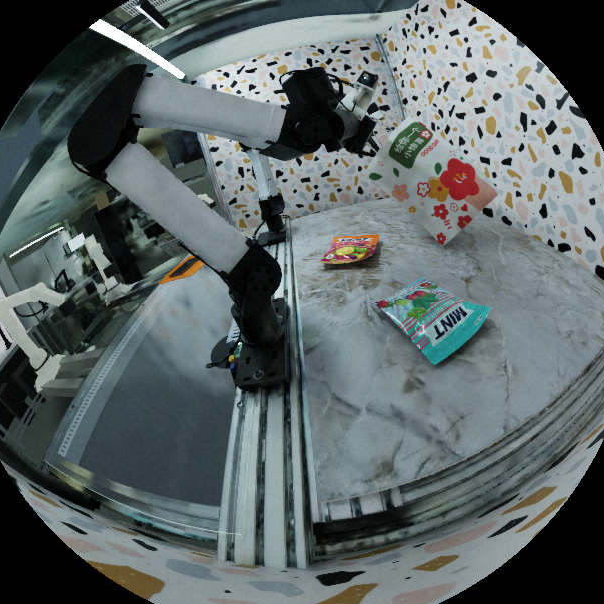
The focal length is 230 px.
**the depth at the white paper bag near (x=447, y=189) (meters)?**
0.394 m

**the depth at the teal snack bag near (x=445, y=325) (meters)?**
0.272 m

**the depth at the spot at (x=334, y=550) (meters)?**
0.135 m

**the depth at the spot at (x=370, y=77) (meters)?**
0.254 m

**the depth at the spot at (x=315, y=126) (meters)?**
0.242 m

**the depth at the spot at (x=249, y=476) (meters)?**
0.197 m

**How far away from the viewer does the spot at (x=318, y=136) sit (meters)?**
0.250 m

